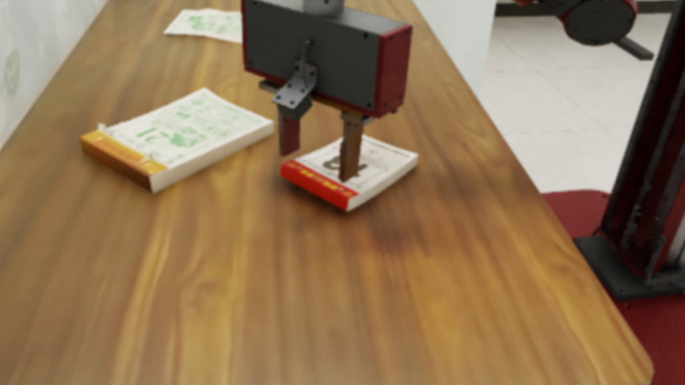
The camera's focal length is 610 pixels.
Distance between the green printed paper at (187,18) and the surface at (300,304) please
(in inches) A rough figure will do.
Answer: 29 inches
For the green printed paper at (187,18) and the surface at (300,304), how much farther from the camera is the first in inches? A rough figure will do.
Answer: 23 inches
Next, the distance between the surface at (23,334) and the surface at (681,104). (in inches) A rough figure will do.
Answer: 38 inches
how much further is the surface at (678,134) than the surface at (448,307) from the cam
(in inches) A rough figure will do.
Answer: 20 inches
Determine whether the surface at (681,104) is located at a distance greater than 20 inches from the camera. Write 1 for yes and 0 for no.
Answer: 1
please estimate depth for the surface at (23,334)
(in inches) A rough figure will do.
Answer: 19 inches
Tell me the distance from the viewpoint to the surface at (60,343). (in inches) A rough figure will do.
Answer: 19 inches
